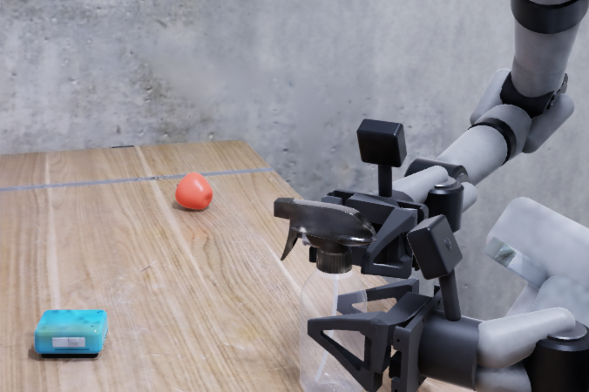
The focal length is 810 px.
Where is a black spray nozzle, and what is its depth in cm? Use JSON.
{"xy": [335, 226], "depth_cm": 70.5}
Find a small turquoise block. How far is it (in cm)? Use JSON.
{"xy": [51, 334], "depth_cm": 79.8}
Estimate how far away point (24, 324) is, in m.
0.88
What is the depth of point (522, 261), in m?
1.11
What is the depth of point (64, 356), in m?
0.81
